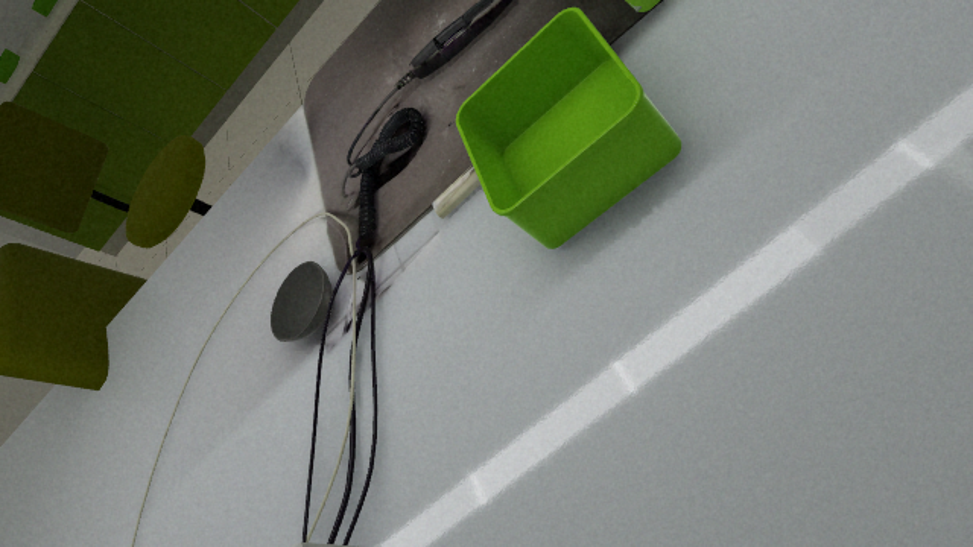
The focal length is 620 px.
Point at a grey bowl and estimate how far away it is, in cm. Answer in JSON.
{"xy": [298, 319], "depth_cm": 67.6}
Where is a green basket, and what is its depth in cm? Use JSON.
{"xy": [558, 110], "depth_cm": 53.7}
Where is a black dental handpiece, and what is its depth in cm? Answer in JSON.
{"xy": [453, 32], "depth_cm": 64.8}
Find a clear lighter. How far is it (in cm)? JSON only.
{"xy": [444, 202], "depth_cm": 58.0}
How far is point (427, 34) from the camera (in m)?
0.732
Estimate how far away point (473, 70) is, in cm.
64.4
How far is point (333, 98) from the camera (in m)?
0.828
